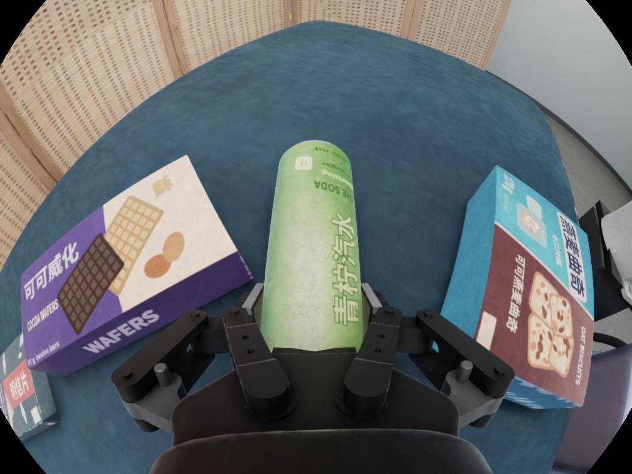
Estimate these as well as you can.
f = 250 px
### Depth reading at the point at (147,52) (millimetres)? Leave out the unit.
441

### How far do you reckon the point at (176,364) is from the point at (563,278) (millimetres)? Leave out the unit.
239

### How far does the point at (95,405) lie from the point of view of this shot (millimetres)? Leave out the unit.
110

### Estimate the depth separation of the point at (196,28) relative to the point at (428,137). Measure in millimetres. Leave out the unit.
243

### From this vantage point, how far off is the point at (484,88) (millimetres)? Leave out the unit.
378

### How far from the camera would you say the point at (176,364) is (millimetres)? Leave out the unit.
76

